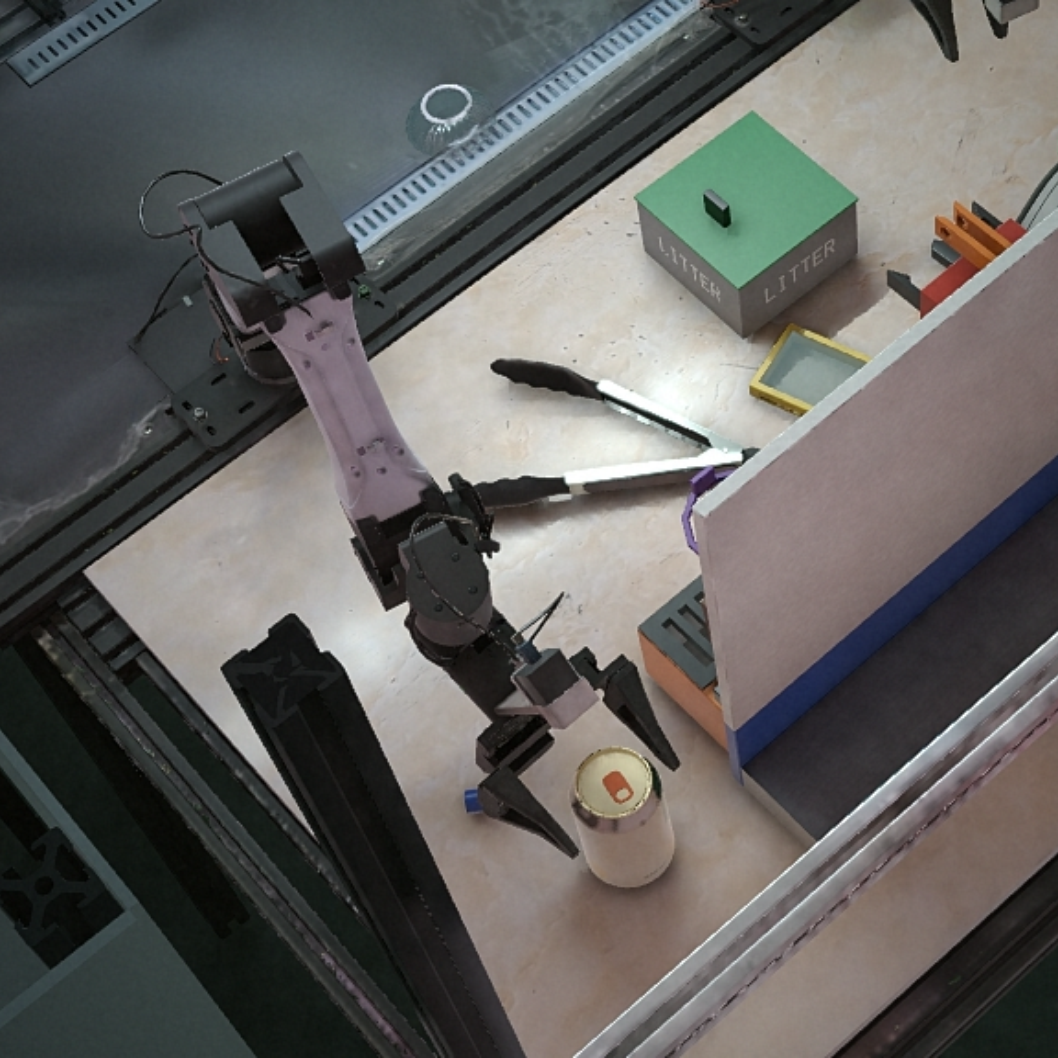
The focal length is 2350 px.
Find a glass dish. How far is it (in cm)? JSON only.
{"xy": [452, 122], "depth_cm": 206.5}
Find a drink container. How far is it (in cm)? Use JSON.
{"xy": [629, 799], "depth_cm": 162.3}
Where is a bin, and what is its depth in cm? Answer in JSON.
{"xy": [757, 210], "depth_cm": 192.6}
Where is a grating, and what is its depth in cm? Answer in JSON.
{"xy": [682, 605], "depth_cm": 174.4}
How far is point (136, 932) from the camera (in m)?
0.767
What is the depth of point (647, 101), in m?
2.105
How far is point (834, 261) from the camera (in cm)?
196.8
